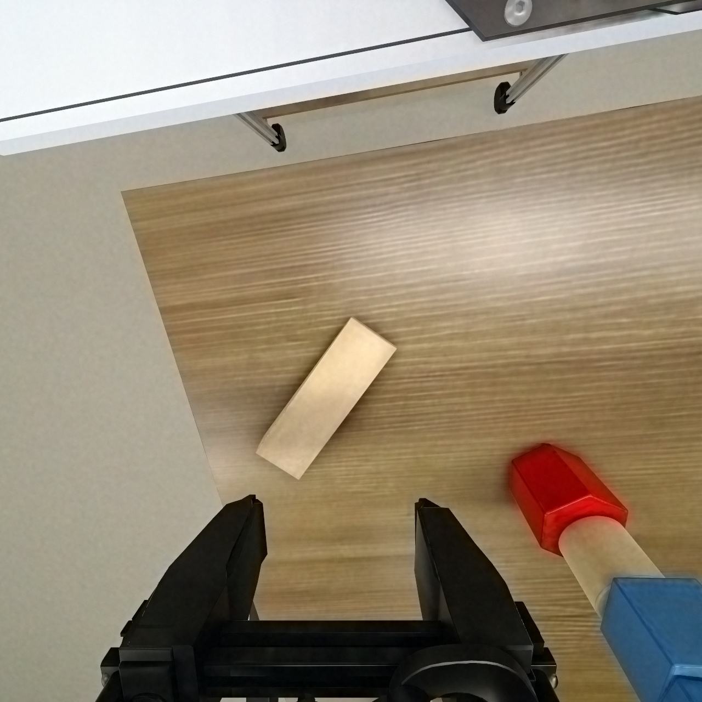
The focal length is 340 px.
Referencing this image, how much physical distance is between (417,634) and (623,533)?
0.12 metres

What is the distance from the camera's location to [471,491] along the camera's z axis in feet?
0.68

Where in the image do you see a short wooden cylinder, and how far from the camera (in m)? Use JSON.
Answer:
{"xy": [593, 564], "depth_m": 0.143}

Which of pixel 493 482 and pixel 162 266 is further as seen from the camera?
pixel 493 482

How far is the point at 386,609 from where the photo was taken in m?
0.25

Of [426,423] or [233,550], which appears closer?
[233,550]

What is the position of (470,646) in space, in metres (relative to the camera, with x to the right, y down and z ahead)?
(0.023, 0.057, 0.066)

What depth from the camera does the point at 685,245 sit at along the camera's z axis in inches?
6.12

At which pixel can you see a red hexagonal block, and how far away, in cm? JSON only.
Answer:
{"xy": [552, 477], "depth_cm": 17.4}

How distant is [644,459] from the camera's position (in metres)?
0.19

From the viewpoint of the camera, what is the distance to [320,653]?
0.254ft

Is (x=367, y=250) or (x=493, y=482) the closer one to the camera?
(x=367, y=250)

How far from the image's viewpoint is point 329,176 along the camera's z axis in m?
0.16

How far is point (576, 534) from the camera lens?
15.6cm

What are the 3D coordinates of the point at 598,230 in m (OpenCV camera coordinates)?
(0.112, -0.054, 0.156)

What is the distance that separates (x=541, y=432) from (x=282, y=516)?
6.55 inches

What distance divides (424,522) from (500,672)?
0.04 metres

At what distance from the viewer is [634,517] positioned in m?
0.21

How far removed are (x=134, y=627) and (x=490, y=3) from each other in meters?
0.23
